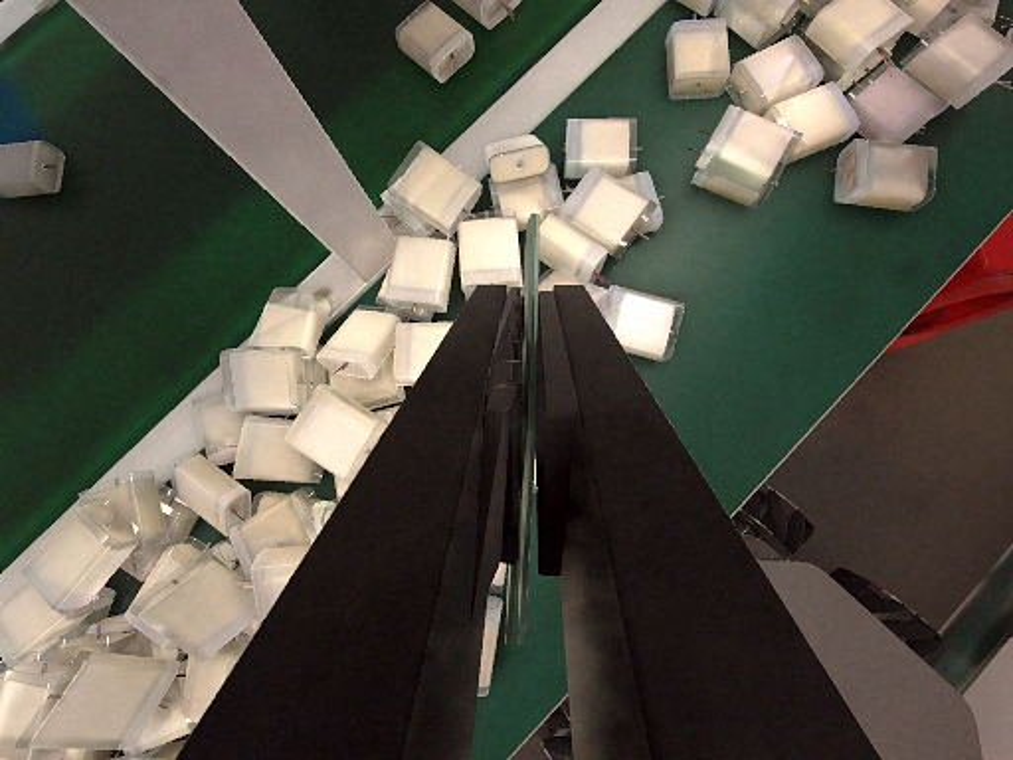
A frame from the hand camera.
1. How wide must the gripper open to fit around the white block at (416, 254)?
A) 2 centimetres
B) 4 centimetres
B)
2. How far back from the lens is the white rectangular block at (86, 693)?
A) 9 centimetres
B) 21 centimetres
B)
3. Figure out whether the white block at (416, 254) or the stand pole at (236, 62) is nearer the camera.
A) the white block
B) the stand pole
B)
